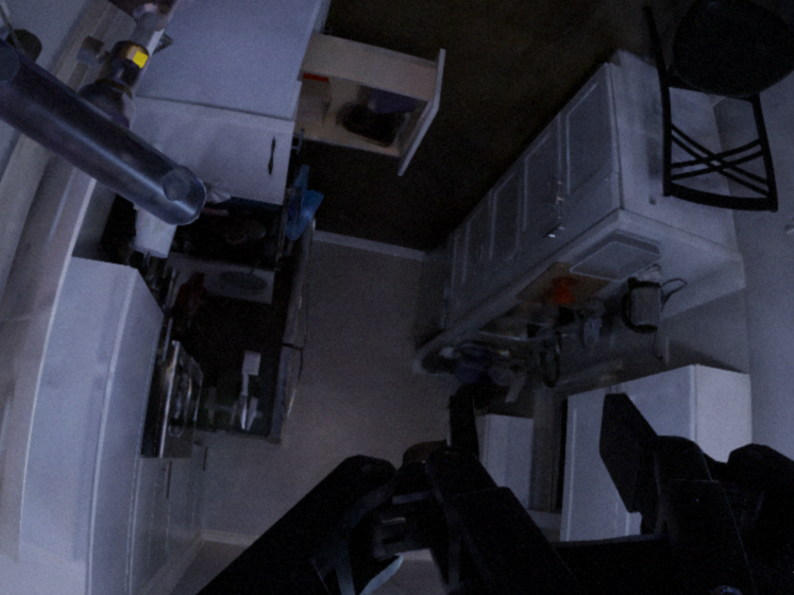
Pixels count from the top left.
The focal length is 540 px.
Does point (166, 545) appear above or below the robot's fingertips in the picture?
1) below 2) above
1
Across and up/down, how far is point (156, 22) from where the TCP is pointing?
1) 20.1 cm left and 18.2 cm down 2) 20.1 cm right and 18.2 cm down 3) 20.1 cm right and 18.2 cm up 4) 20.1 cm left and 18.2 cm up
4
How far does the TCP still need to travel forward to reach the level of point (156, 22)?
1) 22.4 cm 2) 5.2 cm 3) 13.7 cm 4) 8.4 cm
3
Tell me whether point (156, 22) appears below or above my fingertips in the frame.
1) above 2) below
1
